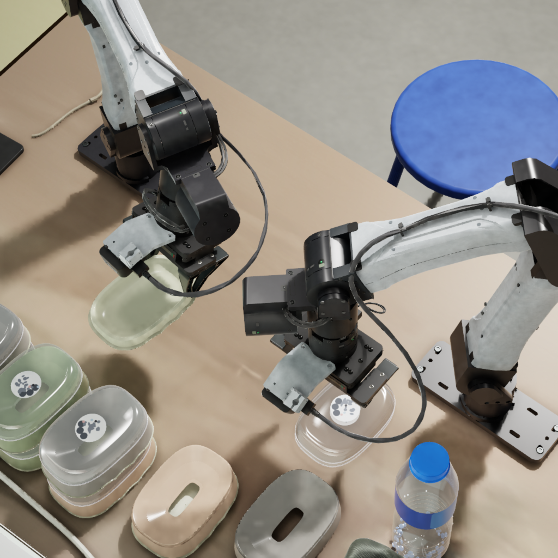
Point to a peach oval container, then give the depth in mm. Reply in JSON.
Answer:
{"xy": [194, 526], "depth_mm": 1502}

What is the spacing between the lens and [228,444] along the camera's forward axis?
1.59 meters

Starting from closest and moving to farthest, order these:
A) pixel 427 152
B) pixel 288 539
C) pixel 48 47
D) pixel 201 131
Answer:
1. pixel 201 131
2. pixel 288 539
3. pixel 48 47
4. pixel 427 152

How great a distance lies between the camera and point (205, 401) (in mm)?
1629

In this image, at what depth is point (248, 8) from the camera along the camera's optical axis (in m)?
3.07

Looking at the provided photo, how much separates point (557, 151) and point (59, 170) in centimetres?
88.6

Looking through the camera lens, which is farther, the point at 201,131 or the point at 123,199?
the point at 123,199

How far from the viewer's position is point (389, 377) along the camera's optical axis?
146.3 cm

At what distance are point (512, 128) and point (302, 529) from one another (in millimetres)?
1000

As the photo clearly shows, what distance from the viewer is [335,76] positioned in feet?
9.62

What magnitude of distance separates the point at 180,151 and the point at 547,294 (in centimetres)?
43.7

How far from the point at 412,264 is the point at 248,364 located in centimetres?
42.9

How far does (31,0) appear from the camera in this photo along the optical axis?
205.8cm

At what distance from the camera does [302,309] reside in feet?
4.44

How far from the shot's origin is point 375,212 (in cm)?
178.3

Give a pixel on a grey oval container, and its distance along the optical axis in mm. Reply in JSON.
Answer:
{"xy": [315, 491], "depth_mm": 1526}

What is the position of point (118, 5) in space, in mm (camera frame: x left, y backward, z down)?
(182, -1413, -310)

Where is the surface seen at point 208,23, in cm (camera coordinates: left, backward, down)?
(17.1, -304.8, -62.4)

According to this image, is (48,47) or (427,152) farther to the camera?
(427,152)
